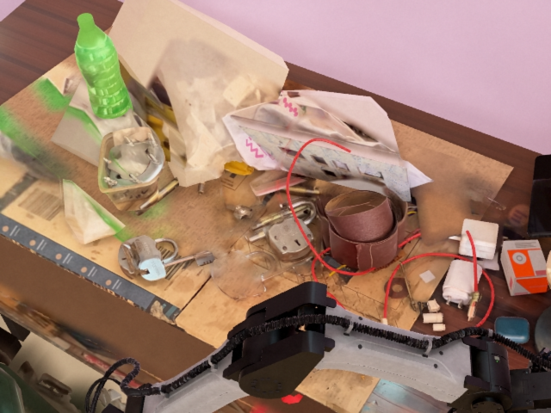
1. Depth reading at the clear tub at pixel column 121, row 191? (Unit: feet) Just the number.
5.1
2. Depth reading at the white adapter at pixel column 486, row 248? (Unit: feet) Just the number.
4.9
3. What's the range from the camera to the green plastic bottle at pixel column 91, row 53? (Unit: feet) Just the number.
5.3
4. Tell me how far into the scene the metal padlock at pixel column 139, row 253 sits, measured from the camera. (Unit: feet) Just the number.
5.1
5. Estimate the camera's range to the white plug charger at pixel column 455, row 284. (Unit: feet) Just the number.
4.8
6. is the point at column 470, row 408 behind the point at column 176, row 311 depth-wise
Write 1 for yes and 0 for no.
0
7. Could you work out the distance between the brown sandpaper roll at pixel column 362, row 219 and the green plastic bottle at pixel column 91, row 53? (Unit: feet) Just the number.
1.8
